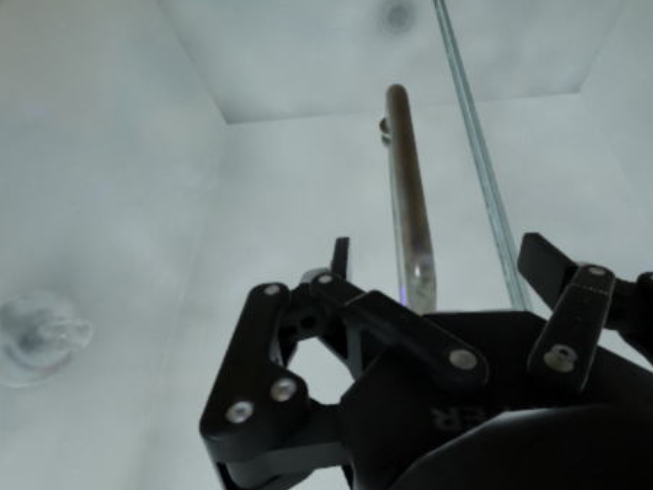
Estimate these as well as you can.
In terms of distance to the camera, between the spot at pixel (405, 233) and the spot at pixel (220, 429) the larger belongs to the spot at pixel (405, 233).
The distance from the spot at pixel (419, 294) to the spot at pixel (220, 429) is 136 mm.
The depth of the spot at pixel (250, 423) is 69 mm.
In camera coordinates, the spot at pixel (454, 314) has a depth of 95 mm.
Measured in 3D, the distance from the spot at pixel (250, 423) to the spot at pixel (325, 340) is 54 mm.
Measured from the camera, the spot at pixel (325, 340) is 120 mm away.
